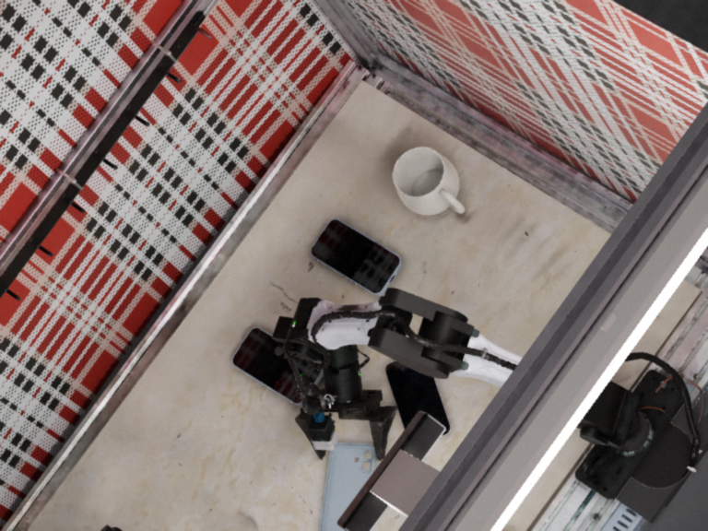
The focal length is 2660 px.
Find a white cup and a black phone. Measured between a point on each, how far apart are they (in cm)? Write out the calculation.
White cup: pixel (440, 181), depth ≈ 422.3 cm
Black phone: pixel (359, 261), depth ≈ 421.2 cm
Difference in the image plane ≈ 18.0 cm
Depth difference = 422.3 - 421.2 = 1.1 cm
Total distance = √(difference in the image plane² + depth difference²) = √(18.0² + 1.1²) = 18.0 cm
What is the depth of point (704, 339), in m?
3.99
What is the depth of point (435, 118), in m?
4.29
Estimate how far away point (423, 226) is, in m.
4.21
